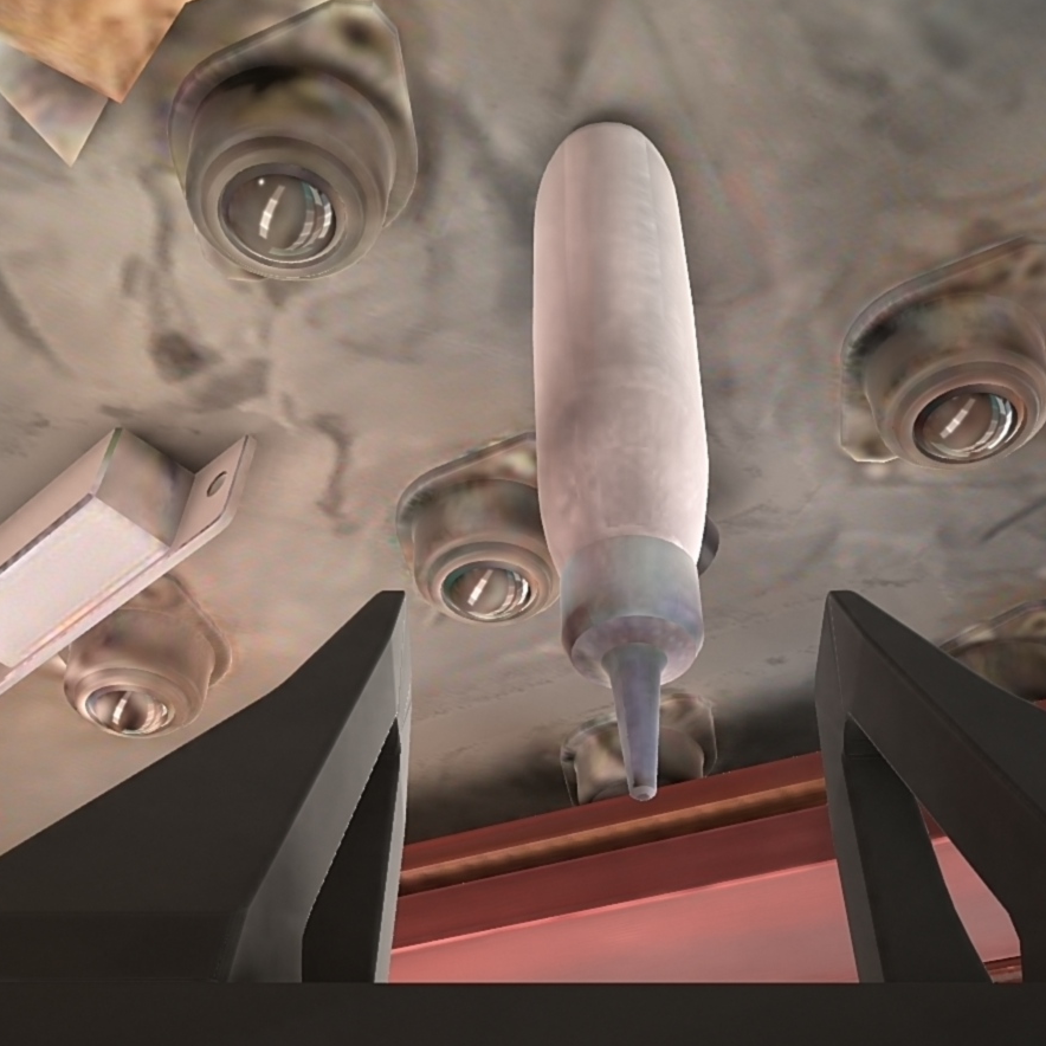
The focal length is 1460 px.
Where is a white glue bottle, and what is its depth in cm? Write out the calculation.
Position in the image: (649, 600)
Opposite edges: (537, 464), (707, 458)
Apparent span = sqrt((707 - 537)**2 + (464 - 458)**2) = 170 px
Actual span ~ 1.9 cm
Distance from the camera = focal length * actual span / apparent span = 1460 * 1.9 / 170 = 16.3 cm
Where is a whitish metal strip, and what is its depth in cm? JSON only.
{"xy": [59, 578], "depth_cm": 23.1}
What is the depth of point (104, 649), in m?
0.256
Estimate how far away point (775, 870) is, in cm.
25.6
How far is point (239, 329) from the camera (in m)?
0.213
